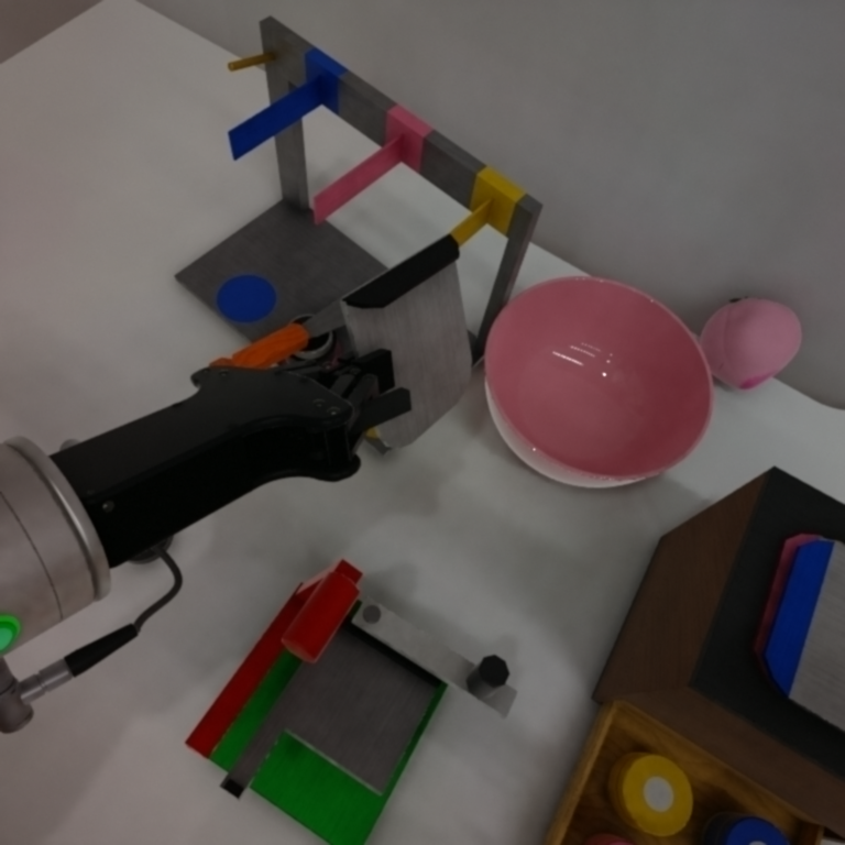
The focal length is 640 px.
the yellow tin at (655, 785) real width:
44 mm
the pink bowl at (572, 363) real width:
148 mm
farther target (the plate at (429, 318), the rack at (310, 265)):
the rack
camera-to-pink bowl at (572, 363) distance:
483 mm
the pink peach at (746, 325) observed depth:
456 mm
